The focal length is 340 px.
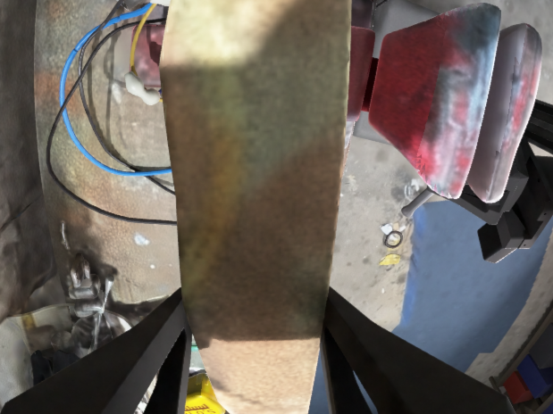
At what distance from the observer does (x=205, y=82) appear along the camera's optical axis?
70 mm

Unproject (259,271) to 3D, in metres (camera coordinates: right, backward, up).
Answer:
(-0.005, -0.093, -0.018)

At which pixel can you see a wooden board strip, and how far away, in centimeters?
[262, 331], 10.4 centimeters

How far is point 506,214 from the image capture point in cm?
26.3

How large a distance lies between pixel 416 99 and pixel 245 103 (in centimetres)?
11.7

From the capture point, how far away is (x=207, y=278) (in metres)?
0.09

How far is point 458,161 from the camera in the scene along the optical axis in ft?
0.50

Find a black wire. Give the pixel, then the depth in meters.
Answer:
(56, 180), 0.165 meters

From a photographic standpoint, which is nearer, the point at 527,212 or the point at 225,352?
the point at 225,352

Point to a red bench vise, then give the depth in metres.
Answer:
[412, 86], 0.155 metres

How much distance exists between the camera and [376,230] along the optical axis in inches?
55.43

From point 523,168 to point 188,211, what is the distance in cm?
27.9

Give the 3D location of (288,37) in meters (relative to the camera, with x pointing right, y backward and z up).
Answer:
(0.003, -0.067, 0.036)

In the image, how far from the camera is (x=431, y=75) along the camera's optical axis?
0.485ft

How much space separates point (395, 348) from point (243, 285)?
4.6 cm

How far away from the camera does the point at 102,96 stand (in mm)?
236

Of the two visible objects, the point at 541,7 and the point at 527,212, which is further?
the point at 541,7

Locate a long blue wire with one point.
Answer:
(72,135)

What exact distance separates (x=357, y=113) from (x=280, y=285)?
0.13m

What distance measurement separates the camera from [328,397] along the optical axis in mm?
96
